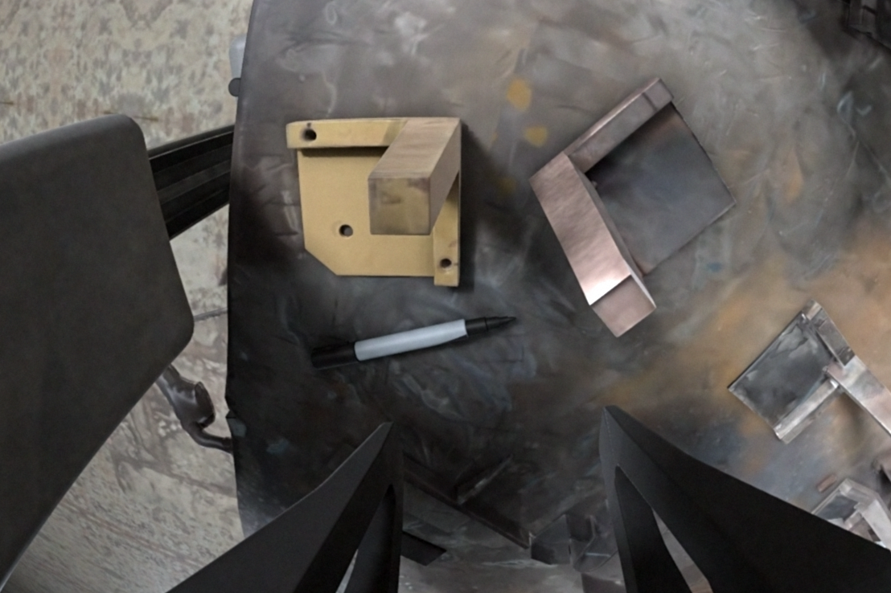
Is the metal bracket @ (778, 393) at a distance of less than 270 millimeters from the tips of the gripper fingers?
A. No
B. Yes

A

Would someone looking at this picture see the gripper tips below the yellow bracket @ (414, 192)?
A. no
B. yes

B

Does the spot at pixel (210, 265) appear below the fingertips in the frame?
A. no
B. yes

A

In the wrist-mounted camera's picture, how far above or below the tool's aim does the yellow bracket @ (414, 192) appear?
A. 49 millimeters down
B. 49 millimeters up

B

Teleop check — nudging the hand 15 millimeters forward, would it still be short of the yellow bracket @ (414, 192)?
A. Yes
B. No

A

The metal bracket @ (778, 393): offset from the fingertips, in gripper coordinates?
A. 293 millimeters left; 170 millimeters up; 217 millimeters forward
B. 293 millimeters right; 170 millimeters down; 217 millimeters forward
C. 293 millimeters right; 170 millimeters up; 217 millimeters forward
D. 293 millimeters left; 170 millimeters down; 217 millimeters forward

B

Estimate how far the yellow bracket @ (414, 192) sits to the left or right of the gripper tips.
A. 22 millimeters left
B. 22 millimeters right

A

